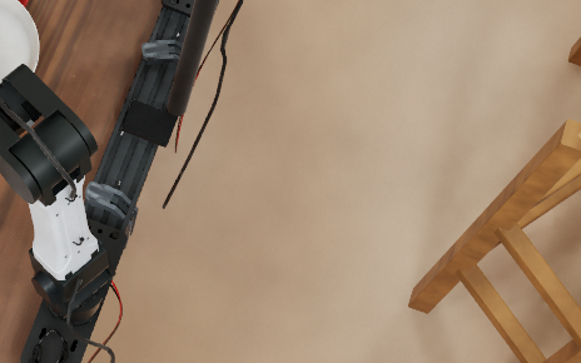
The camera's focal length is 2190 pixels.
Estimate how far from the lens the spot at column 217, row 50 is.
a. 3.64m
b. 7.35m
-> a.
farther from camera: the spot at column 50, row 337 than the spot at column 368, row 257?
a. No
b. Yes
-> a.
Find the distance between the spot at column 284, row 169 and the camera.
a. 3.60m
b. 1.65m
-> a.
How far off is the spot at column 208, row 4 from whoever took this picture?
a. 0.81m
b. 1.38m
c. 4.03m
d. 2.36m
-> d.
